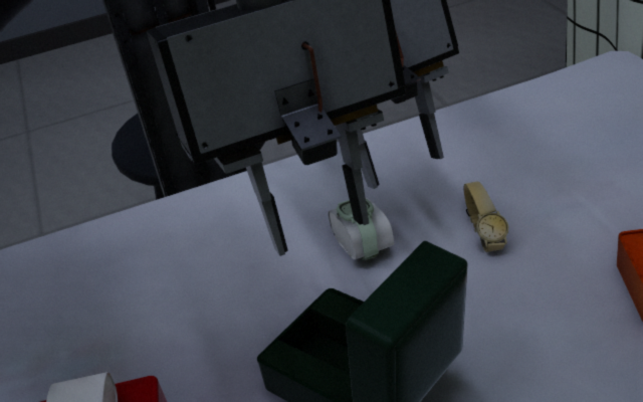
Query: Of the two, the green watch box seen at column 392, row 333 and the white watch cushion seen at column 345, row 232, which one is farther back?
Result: the white watch cushion
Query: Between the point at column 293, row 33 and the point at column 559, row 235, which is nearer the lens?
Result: the point at column 293, row 33
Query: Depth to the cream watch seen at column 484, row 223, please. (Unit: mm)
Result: around 834 mm
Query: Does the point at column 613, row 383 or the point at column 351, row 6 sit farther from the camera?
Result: the point at column 613, row 383
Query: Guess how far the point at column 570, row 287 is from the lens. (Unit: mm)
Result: around 787 mm
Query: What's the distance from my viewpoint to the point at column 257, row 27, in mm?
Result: around 526 mm
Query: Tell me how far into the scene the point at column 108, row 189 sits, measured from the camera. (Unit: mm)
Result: around 2393 mm
